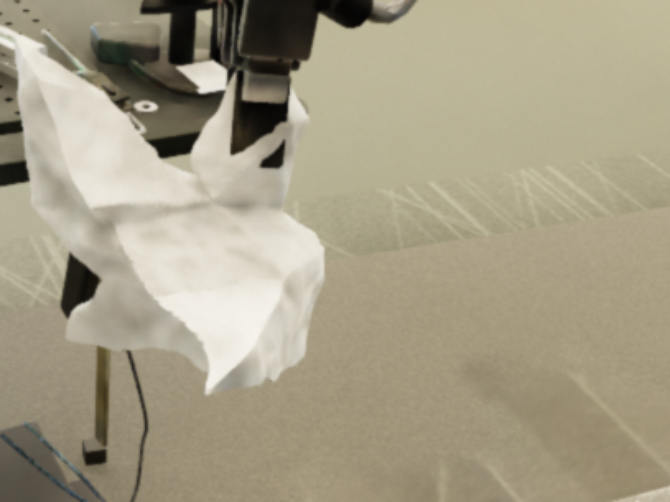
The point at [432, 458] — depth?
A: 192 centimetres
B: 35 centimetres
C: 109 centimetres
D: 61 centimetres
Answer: A
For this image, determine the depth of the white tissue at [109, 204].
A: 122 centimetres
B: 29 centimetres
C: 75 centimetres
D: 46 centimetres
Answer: D
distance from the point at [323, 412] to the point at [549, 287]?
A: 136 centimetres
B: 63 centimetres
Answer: B
